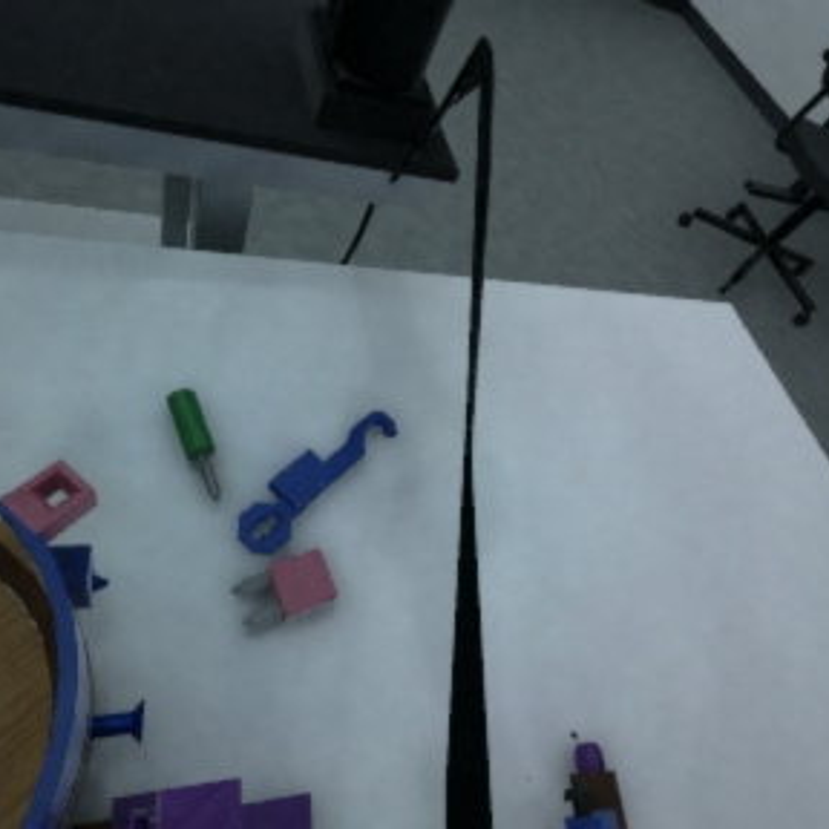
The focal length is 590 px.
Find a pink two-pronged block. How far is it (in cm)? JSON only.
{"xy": [286, 582], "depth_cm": 32.4}
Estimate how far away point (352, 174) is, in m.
0.457
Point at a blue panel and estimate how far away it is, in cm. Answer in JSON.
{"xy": [21, 505], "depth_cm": 19.6}
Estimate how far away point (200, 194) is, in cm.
44.3
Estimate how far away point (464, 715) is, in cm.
15.0
